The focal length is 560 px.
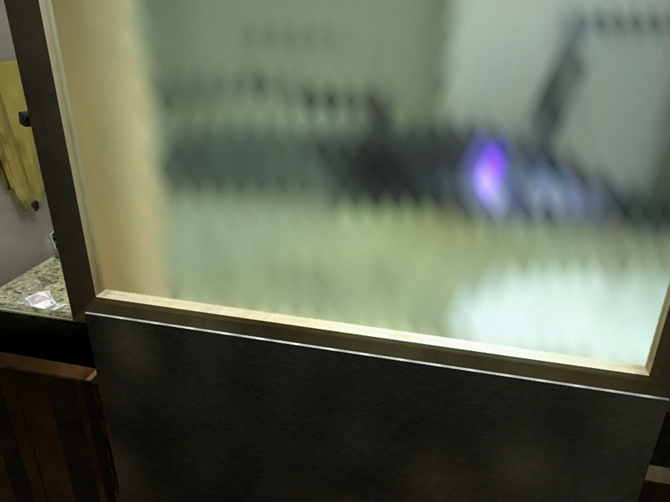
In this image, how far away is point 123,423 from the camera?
90.6 centimetres

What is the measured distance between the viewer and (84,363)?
88.6cm

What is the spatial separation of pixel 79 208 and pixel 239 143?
25.6cm

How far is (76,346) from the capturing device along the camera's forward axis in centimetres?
87.5

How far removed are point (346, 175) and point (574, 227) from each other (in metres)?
0.262

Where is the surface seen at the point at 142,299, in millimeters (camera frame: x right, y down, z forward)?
(-277, 69, 812)

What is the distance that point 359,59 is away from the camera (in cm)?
60.3

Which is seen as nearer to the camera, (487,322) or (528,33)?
(528,33)

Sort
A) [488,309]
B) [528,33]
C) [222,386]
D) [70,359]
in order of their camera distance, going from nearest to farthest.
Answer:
1. [528,33]
2. [488,309]
3. [222,386]
4. [70,359]

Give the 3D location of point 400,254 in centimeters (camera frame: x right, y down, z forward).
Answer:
(7.9, 0.4, 68.4)

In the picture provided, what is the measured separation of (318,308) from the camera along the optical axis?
0.745 m

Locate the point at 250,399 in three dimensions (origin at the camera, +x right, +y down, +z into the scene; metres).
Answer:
(-0.122, 0.216, 0.818)

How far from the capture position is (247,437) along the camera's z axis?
85.1 centimetres

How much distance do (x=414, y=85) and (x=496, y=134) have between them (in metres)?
0.102

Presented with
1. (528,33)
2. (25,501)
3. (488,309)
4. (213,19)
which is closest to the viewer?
(528,33)

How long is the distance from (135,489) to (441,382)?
58.8 cm

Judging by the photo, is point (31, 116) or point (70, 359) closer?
point (31, 116)

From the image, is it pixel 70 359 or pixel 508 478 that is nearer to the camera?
pixel 508 478

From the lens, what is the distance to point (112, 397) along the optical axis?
2.912ft

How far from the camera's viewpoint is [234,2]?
2.005 ft

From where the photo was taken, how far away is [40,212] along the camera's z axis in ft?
8.941

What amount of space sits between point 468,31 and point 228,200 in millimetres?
345

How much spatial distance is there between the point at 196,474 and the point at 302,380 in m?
0.289
